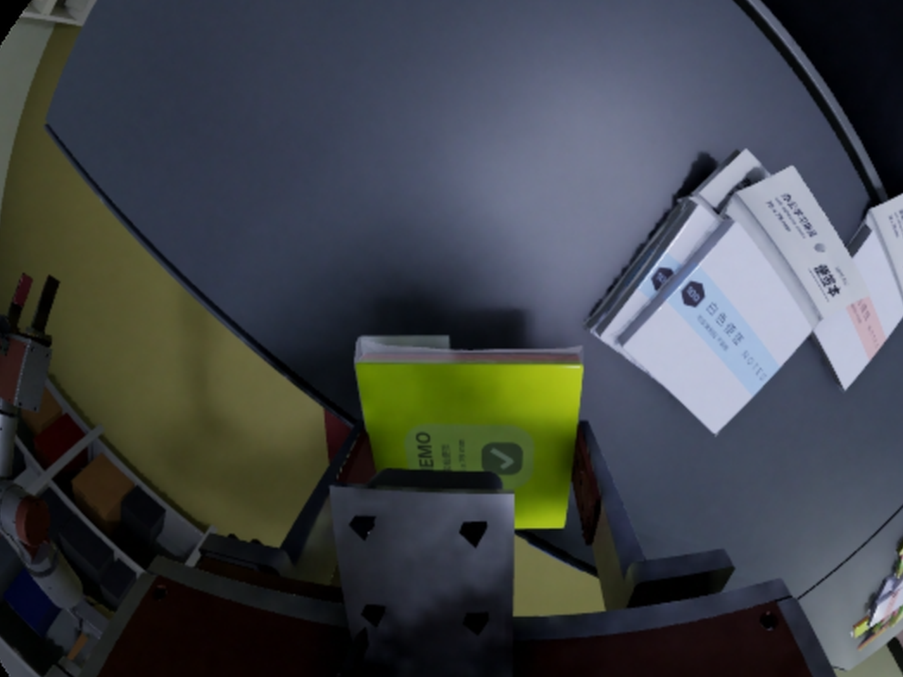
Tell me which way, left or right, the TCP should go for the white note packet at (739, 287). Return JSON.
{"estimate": "right"}
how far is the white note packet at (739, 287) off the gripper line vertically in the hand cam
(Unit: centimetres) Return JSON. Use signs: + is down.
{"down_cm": -5.8}
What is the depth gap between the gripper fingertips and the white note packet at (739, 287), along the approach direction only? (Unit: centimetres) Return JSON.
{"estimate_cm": 3.0}
